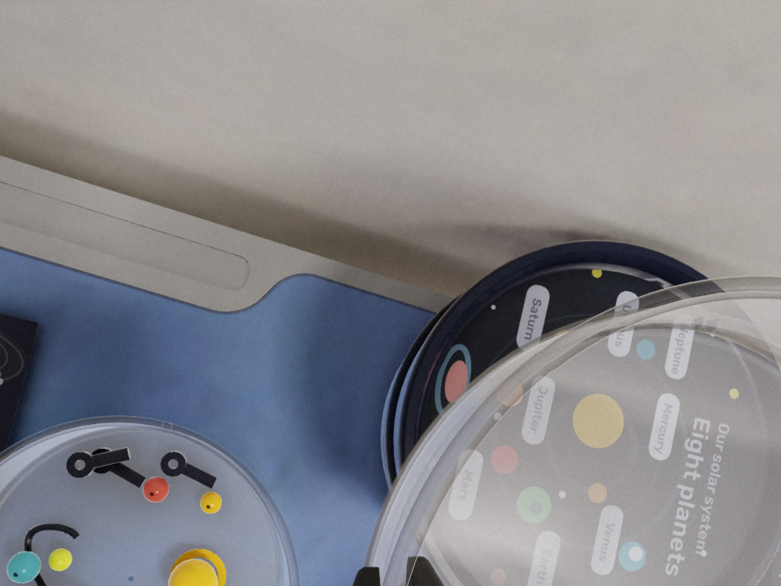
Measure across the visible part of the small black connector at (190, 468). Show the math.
Actual size ≈ 2.0 cm
Edge pixels: (161, 460), (212, 474)
Apparent size = √((212 − 161)² + (474 − 460)²) = 53 px
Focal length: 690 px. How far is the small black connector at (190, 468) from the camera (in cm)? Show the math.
Distance from the camera = focal length × actual size / apparent size = 690 × 2.0 / 53 = 26.0 cm
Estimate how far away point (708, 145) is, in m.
0.154
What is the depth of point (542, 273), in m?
0.213
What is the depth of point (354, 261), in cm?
35.9
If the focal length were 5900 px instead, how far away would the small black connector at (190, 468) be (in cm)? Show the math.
Distance from the camera = focal length × actual size / apparent size = 5900 × 2.0 / 53 = 222.6 cm
